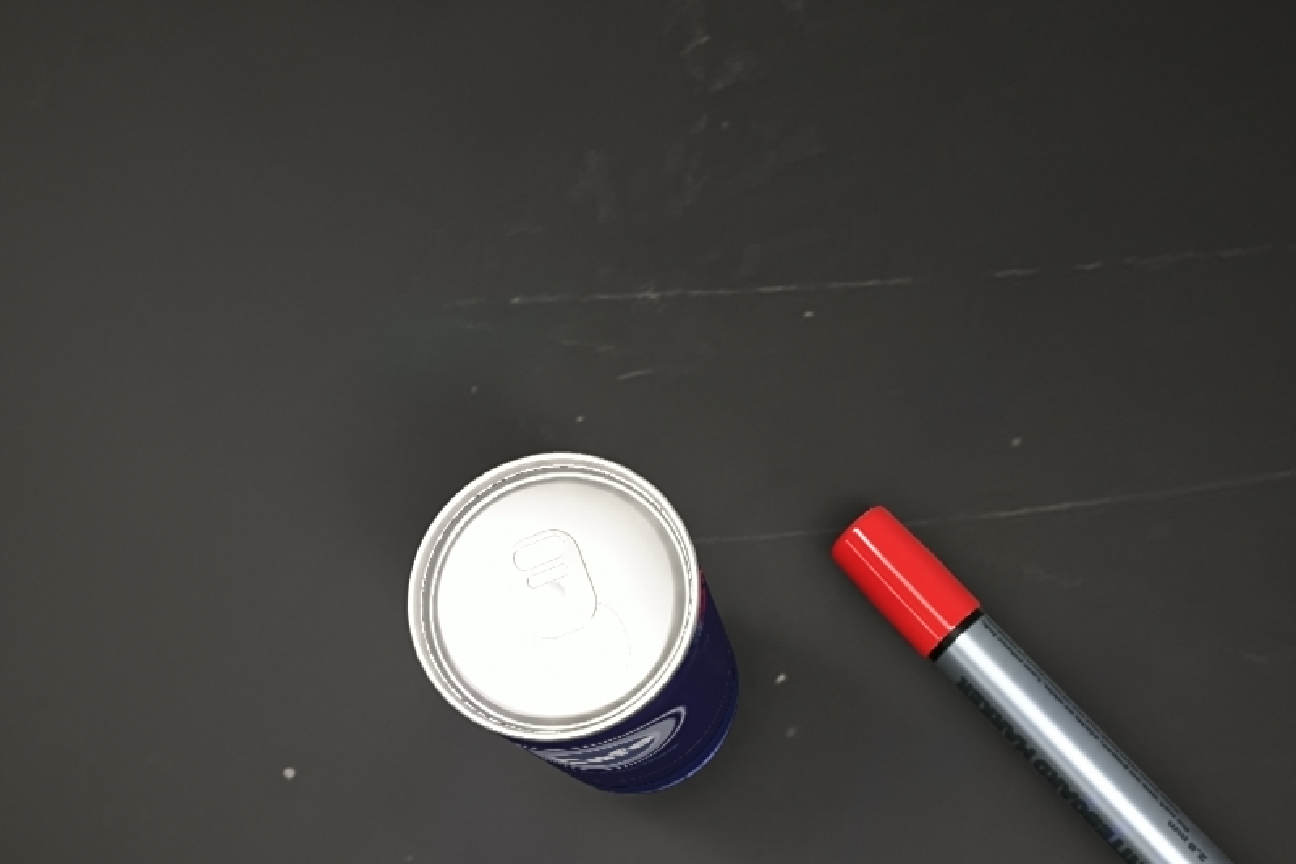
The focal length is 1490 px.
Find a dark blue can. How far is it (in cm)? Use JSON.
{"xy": [643, 667], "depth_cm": 25.4}
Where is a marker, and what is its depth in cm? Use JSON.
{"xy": [1152, 856], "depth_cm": 32.4}
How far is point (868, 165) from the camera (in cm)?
39.7
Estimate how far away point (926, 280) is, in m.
0.386
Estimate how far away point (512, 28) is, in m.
0.415
